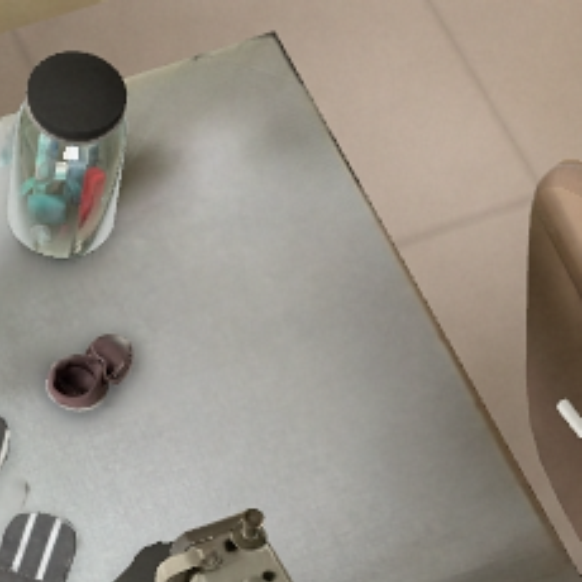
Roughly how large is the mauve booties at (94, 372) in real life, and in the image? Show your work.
True span ≈ 8.8 cm
Edges: (50, 399), (131, 351)
Apparent span = √((131 − 50)² + (399 − 351)²) = 94 px
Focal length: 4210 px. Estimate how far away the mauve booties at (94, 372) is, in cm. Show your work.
Depth = focal length × true span ÷ apparent span = 4210 × 8.8 ÷ 94 = 394.1 cm
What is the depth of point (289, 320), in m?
3.784
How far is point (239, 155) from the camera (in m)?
3.878
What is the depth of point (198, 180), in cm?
386.1
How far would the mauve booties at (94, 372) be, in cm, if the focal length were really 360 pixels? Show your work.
Depth = focal length × true span ÷ apparent span = 360 × 8.8 ÷ 94 = 33.7 cm
